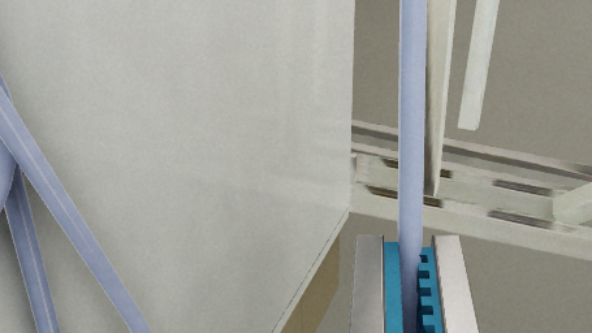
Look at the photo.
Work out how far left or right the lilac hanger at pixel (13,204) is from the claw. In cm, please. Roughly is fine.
9 left
